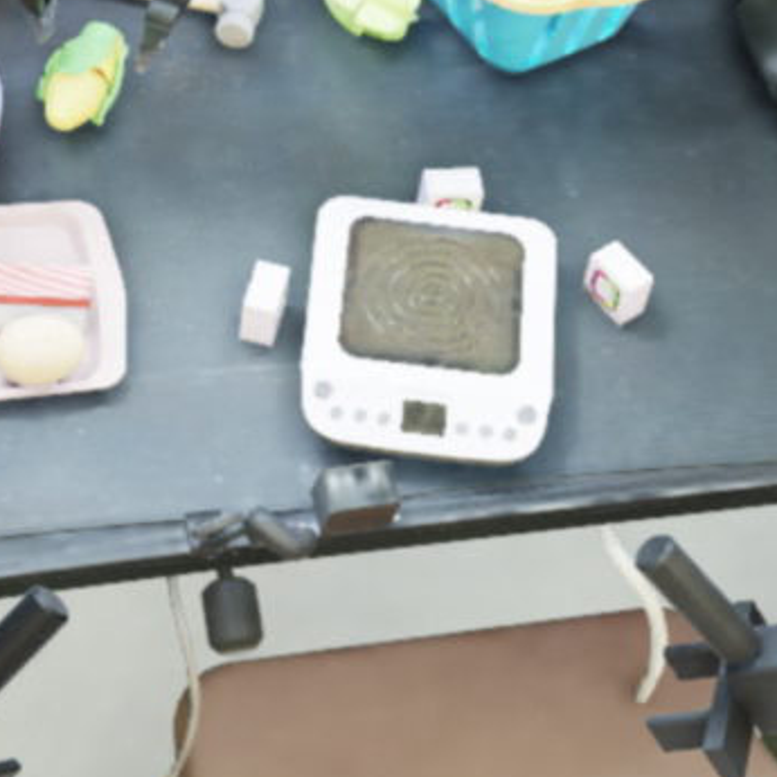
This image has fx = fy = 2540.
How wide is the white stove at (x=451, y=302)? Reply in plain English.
The white stove at (x=451, y=302) measures 0.16 meters across.
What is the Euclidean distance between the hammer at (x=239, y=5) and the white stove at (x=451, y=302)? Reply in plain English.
The distance from the hammer at (x=239, y=5) to the white stove at (x=451, y=302) is 0.29 meters.
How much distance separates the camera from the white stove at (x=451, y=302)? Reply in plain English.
The z-distance from the camera to the white stove at (x=451, y=302) is 1.60 meters.
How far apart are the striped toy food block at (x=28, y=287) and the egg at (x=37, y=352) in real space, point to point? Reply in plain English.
The distance from the striped toy food block at (x=28, y=287) to the egg at (x=37, y=352) is 0.05 meters.
